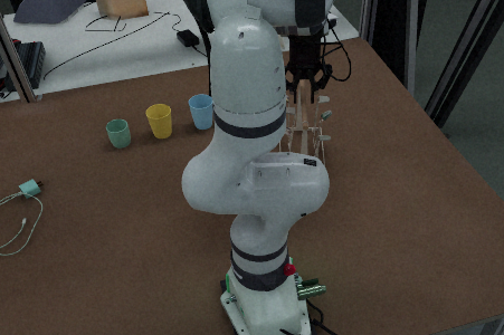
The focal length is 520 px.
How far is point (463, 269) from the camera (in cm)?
121.1
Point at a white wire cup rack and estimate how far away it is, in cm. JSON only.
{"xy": [303, 123], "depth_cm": 129.4}
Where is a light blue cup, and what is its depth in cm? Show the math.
Location: (197, 102)
Edges: (200, 94), (200, 129)
Size in pixels = 129 - 94 = 35 px
Real size: about 10.7 cm
Distance = focal length * real size / size in pixels = 520 * 10.7 / 35 = 159.0 cm
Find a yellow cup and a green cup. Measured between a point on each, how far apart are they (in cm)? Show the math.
Yellow cup: pixel (162, 128), depth: about 155.3 cm
Green cup: pixel (119, 140), depth: about 153.7 cm
Gap across the image: about 13.0 cm
Depth gap = 155.3 - 153.7 = 1.6 cm
Total distance = sqrt(gap across the image^2 + depth gap^2) = sqrt(13.0^2 + 1.6^2) = 13.1 cm
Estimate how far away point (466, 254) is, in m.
1.24
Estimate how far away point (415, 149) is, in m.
1.50
